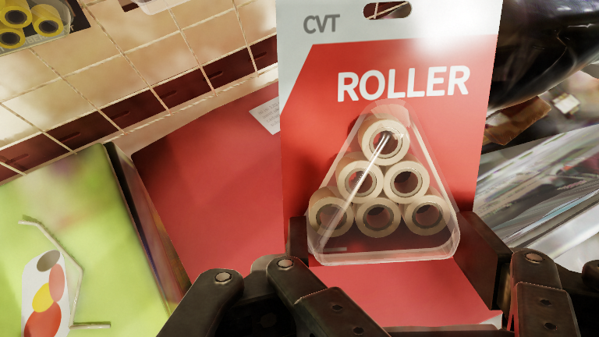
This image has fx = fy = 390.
(1) Kindly provide the distance between the beige wire hook at pixel [79, 269] and the wire rack at pixel [85, 7]. I need it in m. Leave out the unit.
Solution: 0.208
(2) How much extra distance from the camera does the beige wire hook at pixel [79, 269] have compared with the wire rack at pixel [85, 7]? I need it in m. Leave out the unit.
Solution: 0.065
(3) the surface at [525, 73] further than 0.2 m from cam
Solution: yes
(4) distance from camera to the surface at [246, 149]? I need it in m. Leave out the unit.
Solution: 0.439
(5) How far from the camera would you say the surface at [466, 307] is? I need it in m. Leave out the unit.
Solution: 0.359
